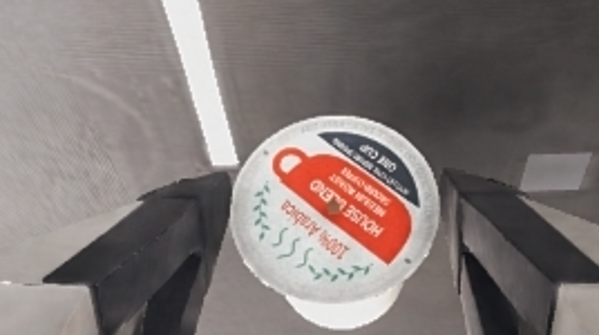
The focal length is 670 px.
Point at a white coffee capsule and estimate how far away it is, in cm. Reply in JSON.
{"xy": [316, 179], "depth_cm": 16.6}
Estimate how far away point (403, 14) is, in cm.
17.5
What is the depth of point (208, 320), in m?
0.324
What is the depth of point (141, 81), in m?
0.198
